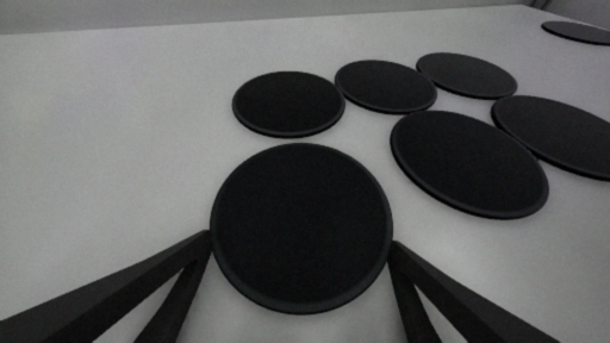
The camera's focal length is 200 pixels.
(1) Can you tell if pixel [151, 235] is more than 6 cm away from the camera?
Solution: yes
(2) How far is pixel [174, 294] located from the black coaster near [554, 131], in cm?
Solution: They're about 30.8 cm apart.
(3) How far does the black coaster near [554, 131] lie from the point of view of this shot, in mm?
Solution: It's about 175 mm away.
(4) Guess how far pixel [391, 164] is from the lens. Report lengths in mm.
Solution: That's 152 mm.
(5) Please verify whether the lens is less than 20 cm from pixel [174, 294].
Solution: yes
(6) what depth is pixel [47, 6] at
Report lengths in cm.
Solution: The depth is 28.0 cm.
